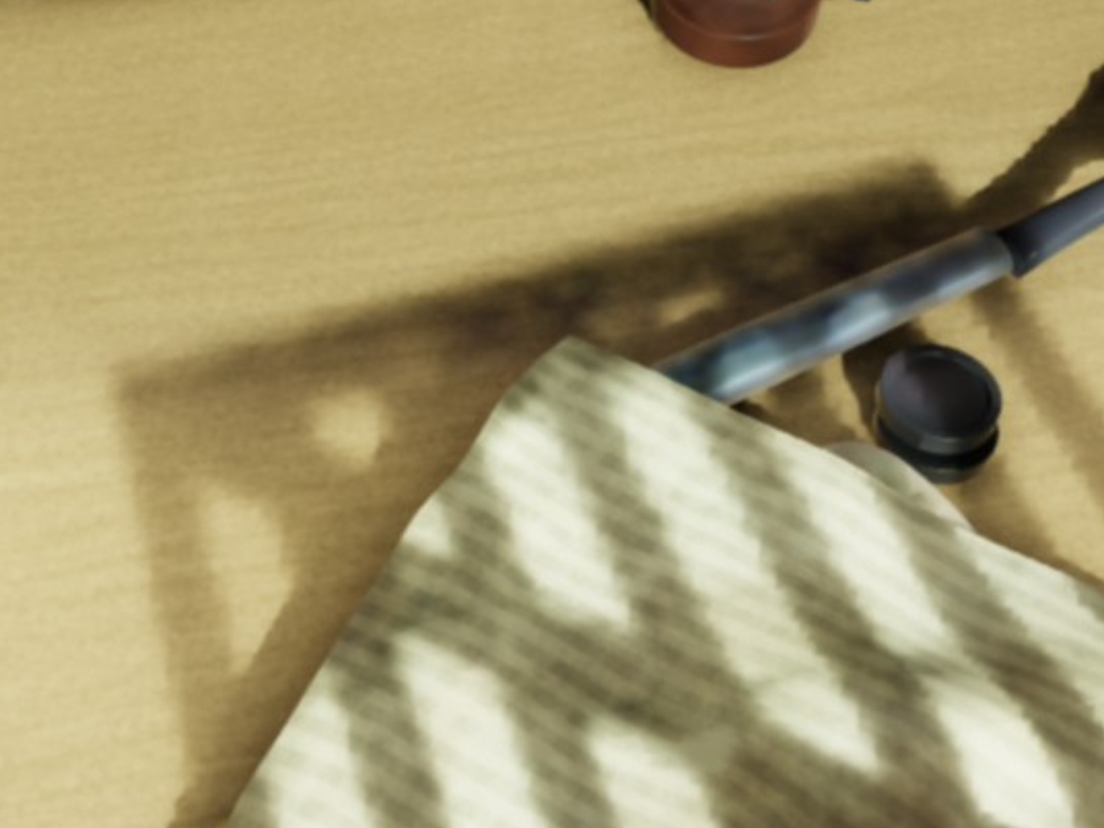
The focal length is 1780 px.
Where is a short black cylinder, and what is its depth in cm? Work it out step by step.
Position in the image: (962, 415)
Edge pixels: (879, 379), (998, 419)
Span in the image = sqrt((998 - 879)**2 + (419 - 379)**2) = 126 px
True span ~ 3.2 cm
Depth = focal length * true span / span in the image = 1780 * 3.2 / 126 = 45.2 cm
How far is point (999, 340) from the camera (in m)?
0.500
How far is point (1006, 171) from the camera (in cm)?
54.6
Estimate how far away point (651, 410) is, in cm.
44.3
